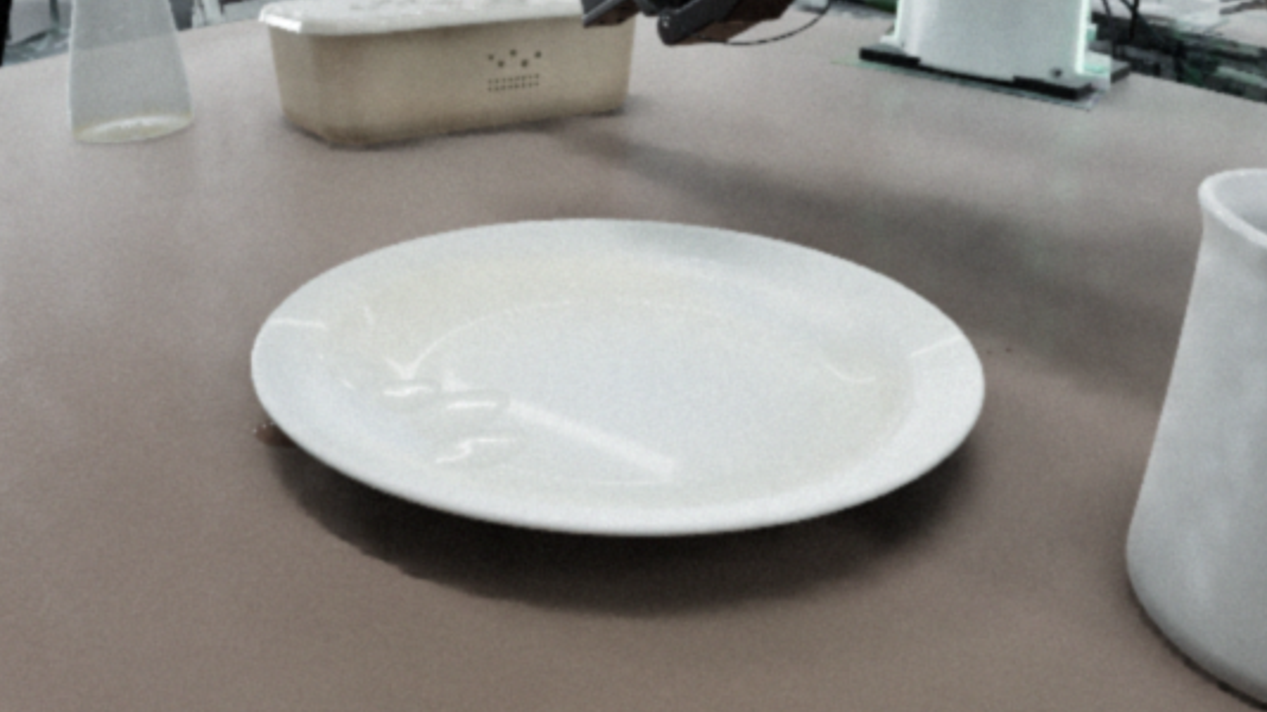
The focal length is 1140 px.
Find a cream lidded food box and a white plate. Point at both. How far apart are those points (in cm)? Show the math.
Cream lidded food box: at (399, 98), depth ≈ 54.2 cm
White plate: at (565, 347), depth ≈ 31.2 cm
Offset in the image plane ≈ 15.0 cm
Depth offset = 54.2 - 31.2 = 23.0 cm
Straight-line distance = √(offset in the image plane² + depth offset²) = √(15.0² + 23.0²) = 27.5 cm
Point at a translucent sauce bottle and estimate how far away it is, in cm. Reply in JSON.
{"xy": [136, 29], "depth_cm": 56.2}
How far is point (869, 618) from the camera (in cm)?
21.3
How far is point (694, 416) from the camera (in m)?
0.275
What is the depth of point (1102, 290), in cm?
37.3
